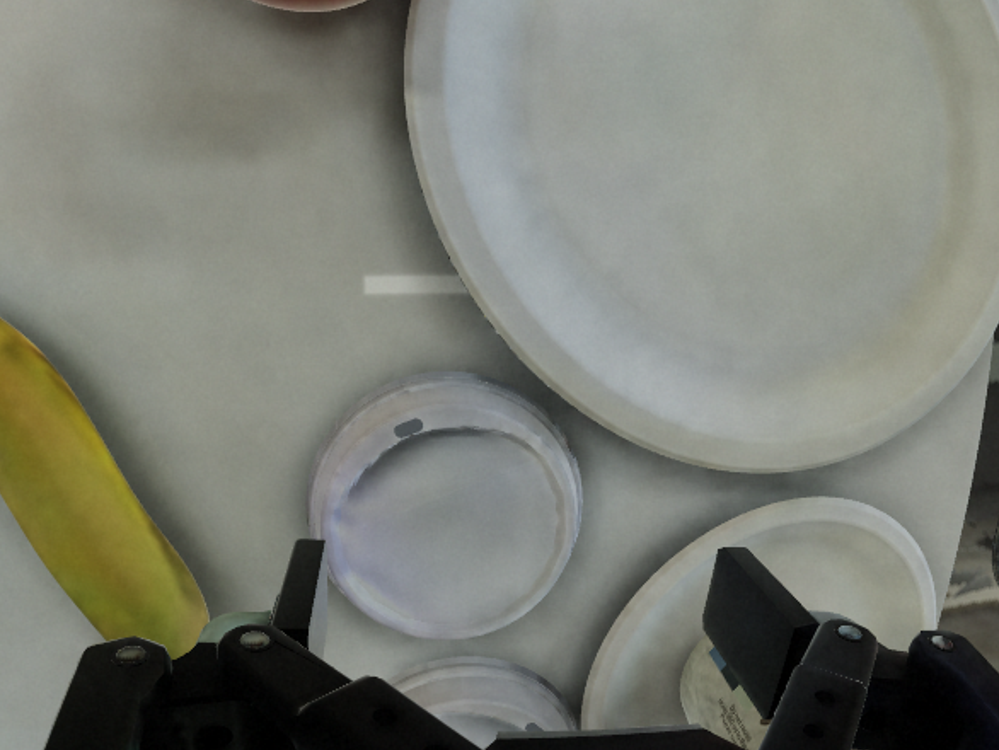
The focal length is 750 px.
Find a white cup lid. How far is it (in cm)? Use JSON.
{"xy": [445, 524], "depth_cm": 22.2}
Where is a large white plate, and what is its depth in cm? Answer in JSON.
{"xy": [750, 109], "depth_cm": 20.2}
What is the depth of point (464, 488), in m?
0.219
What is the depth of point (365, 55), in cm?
20.1
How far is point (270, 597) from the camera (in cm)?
24.7
